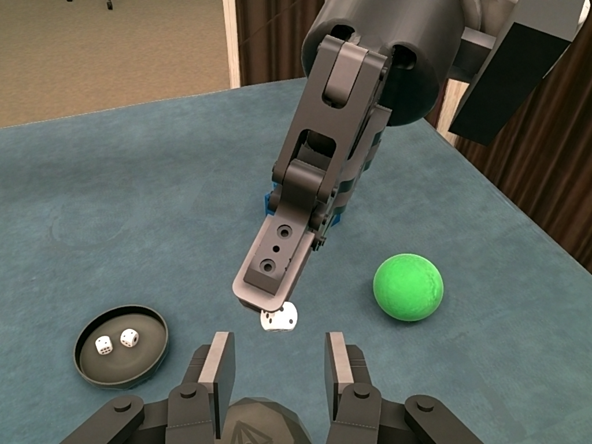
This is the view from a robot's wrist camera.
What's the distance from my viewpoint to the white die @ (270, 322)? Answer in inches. 7.7 inches
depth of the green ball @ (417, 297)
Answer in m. 0.421 meters
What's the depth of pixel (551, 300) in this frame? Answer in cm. 47.8 centimeters
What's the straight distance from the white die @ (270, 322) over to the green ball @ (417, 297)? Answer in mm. 258 millimeters
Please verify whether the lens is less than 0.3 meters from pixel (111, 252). no
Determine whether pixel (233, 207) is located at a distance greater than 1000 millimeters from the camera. no
